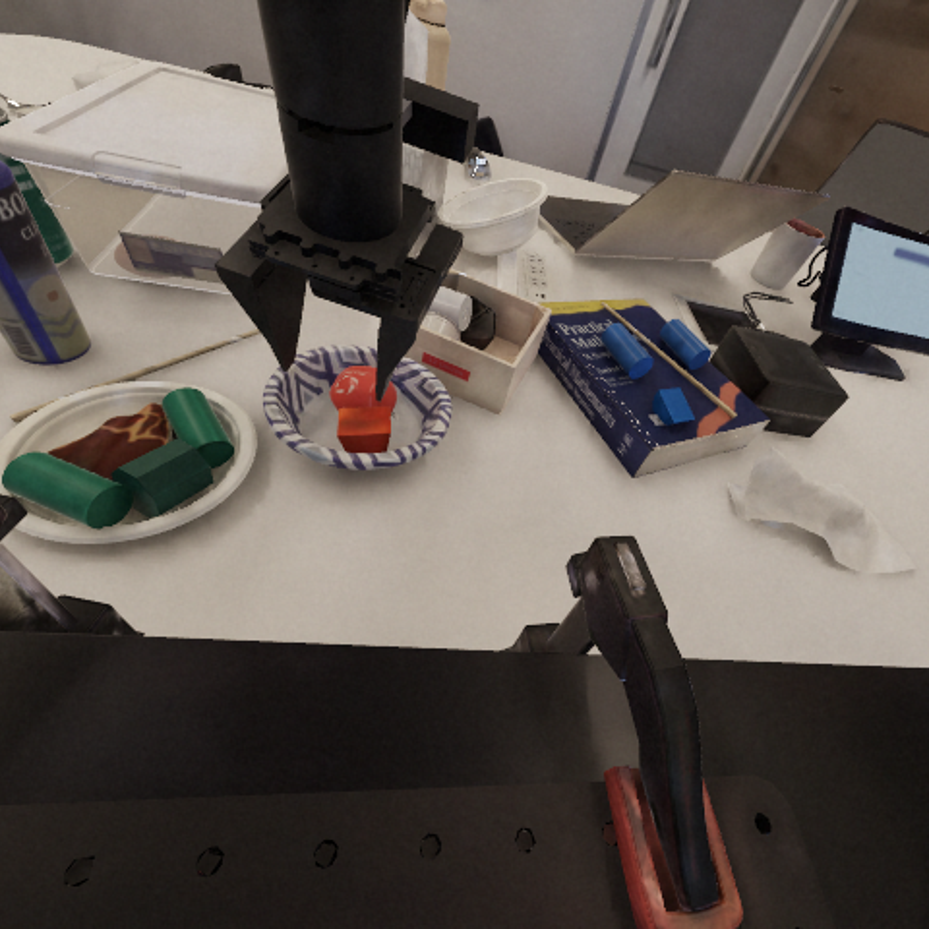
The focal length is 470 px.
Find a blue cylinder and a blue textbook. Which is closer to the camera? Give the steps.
Blue cylinder: pixel (620, 349), depth ≈ 49.8 cm
Blue textbook: pixel (664, 449), depth ≈ 45.3 cm
Comparison: 45.3 < 49.8
Closer: blue textbook
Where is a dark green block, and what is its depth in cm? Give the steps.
Location: (161, 471)
Edges: (149, 452), (179, 503)
Size in pixels = √((179 - 149)² + (503 - 452)²) = 59 px
Real size ≈ 3.8 cm
Distance = focal length × real size / size in pixels = 470 × 3.8 / 59 = 30.3 cm
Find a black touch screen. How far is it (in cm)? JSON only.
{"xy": [897, 283], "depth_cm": 72.9}
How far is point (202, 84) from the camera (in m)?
0.568
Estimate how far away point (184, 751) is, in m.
0.131
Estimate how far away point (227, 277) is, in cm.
26.1
